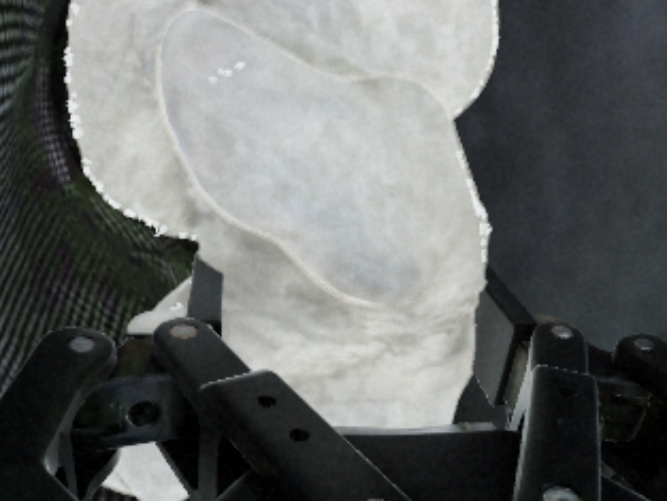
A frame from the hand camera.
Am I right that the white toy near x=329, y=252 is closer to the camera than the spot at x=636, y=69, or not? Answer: Yep
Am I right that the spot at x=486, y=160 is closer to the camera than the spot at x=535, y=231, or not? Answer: Nope
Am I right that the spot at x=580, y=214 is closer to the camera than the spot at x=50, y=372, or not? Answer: Nope
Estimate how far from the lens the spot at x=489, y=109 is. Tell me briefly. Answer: Maybe 39.4 cm.
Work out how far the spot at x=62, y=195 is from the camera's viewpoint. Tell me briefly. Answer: Depth: 42.1 cm.
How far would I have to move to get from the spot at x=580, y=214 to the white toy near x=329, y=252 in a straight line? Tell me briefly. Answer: roughly 16.8 cm
